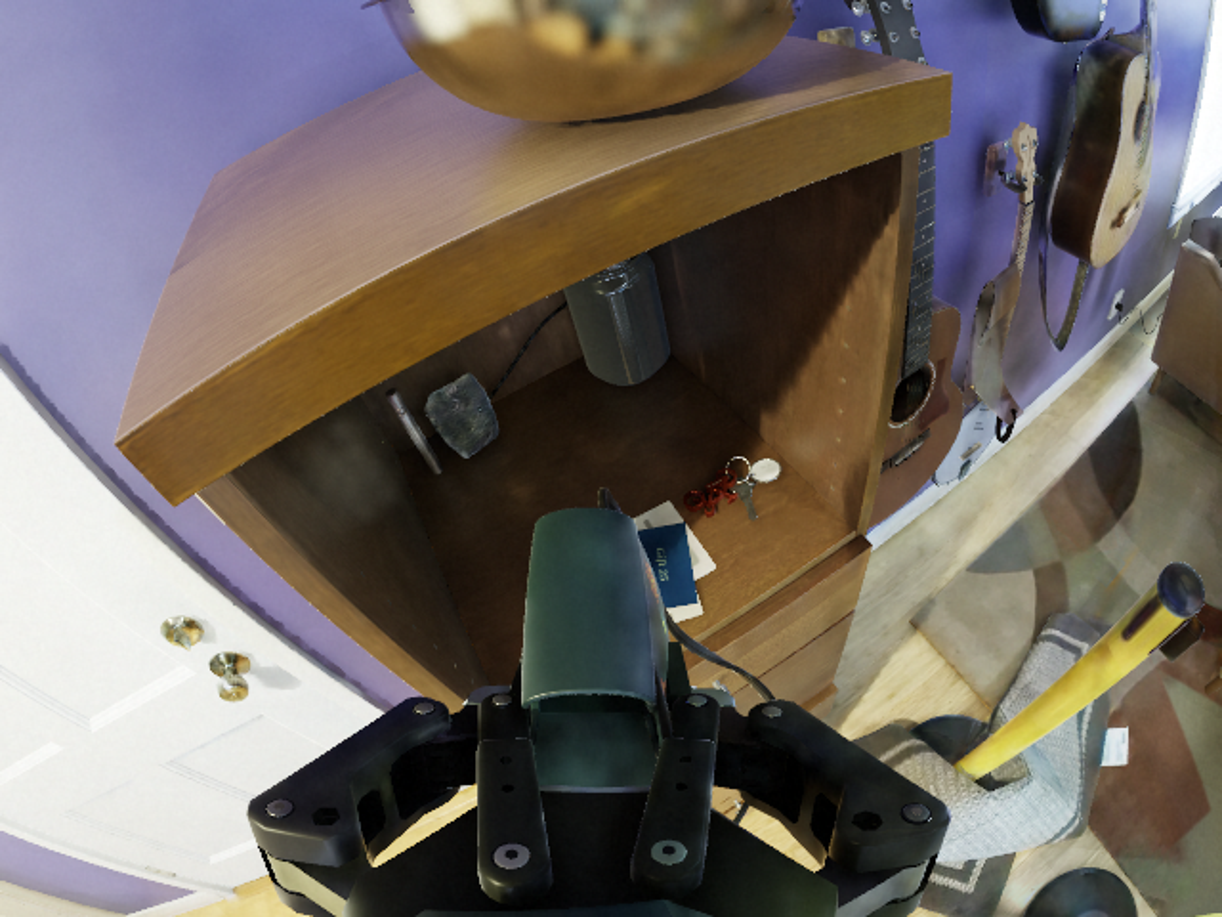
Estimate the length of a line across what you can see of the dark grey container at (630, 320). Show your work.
Real size ≈ 9.5 cm
Edge pixels: (578, 337), (662, 311)
Size in pixels = √((662 − 578)² + (337 − 311)²) = 88 px
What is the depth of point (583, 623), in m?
0.147
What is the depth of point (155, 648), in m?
0.711
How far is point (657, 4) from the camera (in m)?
0.148
